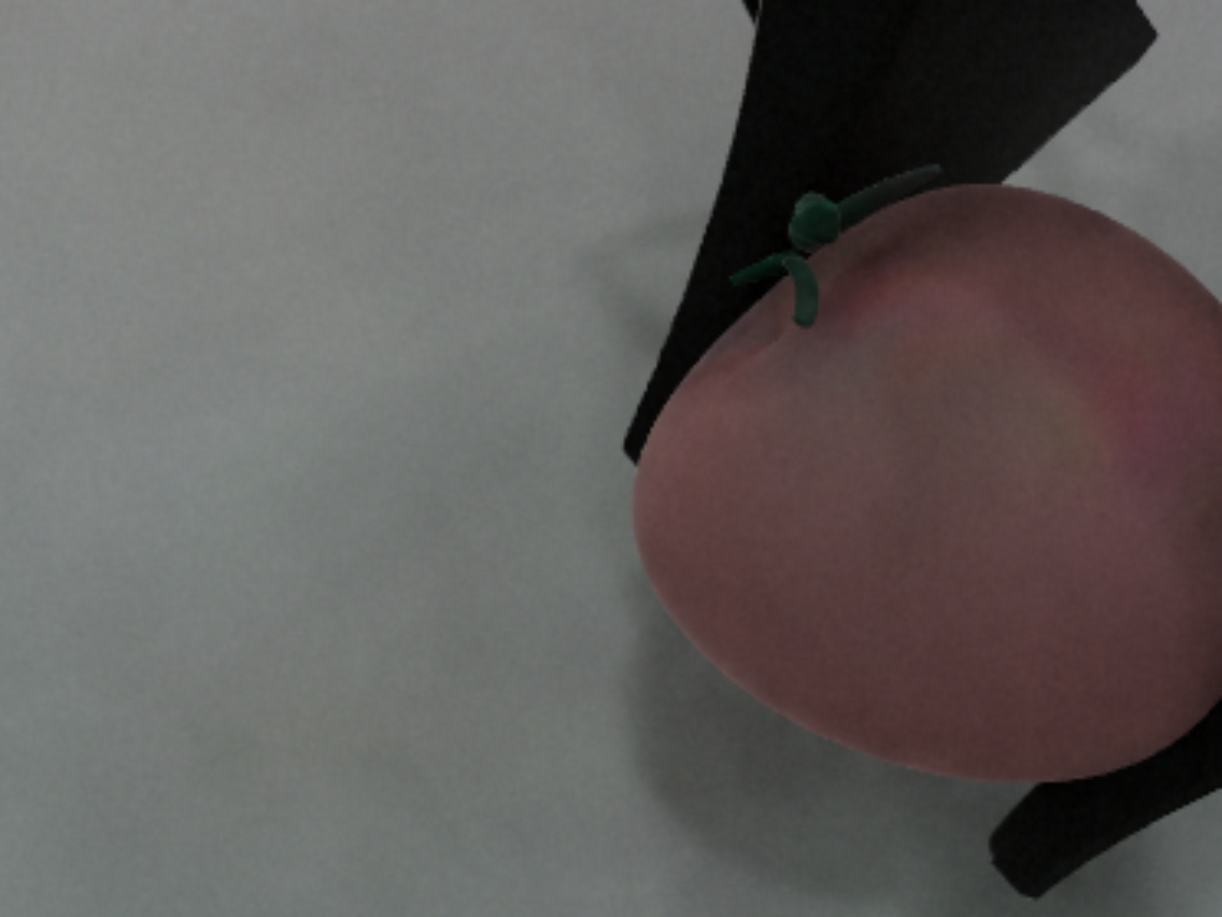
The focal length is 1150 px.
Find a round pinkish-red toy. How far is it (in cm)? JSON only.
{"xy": [973, 455], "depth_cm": 8.4}
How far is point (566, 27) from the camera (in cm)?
24.0
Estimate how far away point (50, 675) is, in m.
0.17
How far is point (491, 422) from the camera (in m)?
0.19
